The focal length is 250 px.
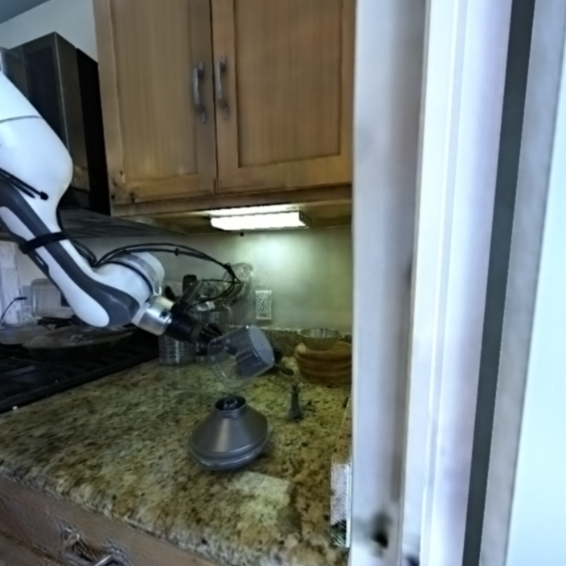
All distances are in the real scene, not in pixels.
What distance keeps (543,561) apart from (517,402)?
124mm

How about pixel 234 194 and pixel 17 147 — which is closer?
pixel 17 147

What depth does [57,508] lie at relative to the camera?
0.400 m

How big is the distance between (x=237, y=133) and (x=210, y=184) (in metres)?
0.135

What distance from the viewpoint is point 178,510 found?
11.86 inches

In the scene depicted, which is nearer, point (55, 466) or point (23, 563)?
point (55, 466)

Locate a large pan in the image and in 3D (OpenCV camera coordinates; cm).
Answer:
(71, 356), at (-60.4, 24.3, 79.2)

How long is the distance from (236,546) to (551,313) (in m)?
0.379

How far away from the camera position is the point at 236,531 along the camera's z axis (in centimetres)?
26.4

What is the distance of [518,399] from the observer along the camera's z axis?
0.151 metres

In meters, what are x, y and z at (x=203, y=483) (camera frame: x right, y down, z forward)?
(-0.107, 0.302, 0.340)

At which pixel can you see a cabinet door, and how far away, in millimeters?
(149, 152), 757 millimeters

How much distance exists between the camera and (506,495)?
0.496 feet

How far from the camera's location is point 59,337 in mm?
805

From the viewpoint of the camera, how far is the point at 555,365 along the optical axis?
140 millimetres

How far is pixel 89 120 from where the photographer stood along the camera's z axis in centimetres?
81.3

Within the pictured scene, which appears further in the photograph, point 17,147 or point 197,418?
point 197,418

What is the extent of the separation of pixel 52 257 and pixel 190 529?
1.412 ft

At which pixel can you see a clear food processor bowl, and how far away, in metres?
(231, 354), 0.532 metres

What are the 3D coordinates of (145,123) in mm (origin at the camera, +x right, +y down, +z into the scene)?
(-340, -400, 761)
